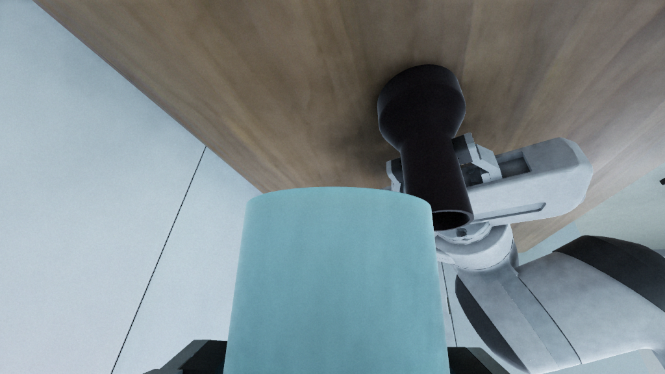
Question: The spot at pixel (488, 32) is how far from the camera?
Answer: ~178 mm

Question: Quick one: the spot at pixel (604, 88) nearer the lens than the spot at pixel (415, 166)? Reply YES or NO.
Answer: NO

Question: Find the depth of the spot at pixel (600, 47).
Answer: ~183 mm

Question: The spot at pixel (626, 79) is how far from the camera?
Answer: ~206 mm

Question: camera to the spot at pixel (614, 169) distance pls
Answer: ~318 mm

